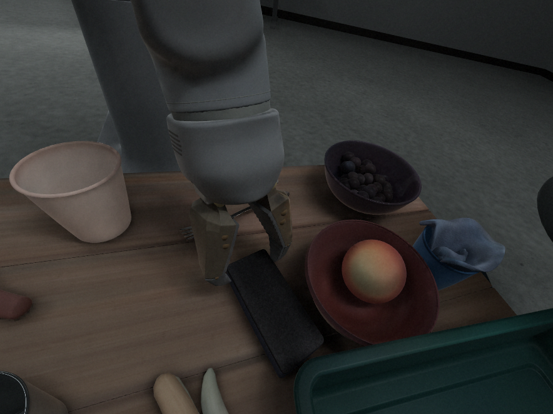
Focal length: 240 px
The black eraser at column 296, row 328 is at a depth of 0.247 metres.
Measured from the camera, the round fruit at column 386, row 271 is 0.257 metres away.
The actual distance between the black eraser at column 296, row 328 and point column 500, row 253 is close to 0.243 metres.
From the viewpoint of this photo, point column 322, row 193 is 0.427 metres away.
As the crow flies, point column 180, row 73 to the round fruit at column 386, row 271 is 0.257 metres.
From where the picture was taken, point column 54, row 182 is about 0.298 metres away.
Point column 182, row 317 lies at a distance from point column 380, row 305 of about 0.227 metres.
Given point column 134, row 273 and point column 180, row 73, the farther one from the lens is point column 134, row 273.
